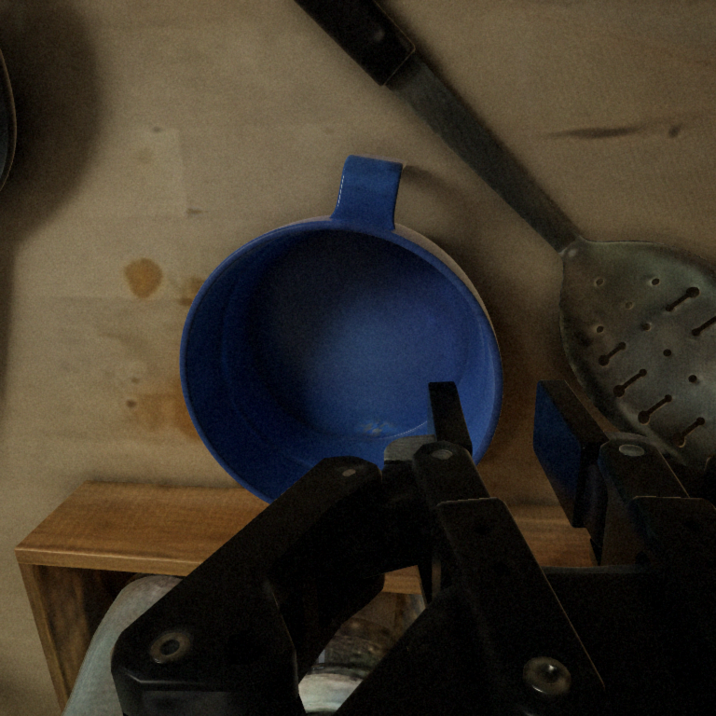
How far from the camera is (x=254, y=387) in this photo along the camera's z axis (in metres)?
0.25

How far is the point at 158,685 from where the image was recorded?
7.5 cm

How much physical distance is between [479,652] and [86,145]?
0.23 metres

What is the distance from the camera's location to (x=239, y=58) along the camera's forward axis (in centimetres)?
21.6

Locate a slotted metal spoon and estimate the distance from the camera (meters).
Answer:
[608,263], 0.218 meters

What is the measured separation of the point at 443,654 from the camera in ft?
0.26

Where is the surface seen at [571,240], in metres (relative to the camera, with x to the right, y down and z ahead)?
(0.076, -0.042, 0.216)

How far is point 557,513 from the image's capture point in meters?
0.25

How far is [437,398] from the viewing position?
154 mm

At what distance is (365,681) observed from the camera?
0.08 m

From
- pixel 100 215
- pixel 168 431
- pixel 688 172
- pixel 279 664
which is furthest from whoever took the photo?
pixel 168 431

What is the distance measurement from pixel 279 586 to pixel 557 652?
0.138 ft

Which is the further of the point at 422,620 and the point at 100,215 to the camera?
the point at 100,215

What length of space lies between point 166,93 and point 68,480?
0.18 metres

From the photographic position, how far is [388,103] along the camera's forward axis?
0.21 metres

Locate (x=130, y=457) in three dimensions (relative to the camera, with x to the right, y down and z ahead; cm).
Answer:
(-10.6, 4.6, 28.5)

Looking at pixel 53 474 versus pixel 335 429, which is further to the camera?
pixel 53 474
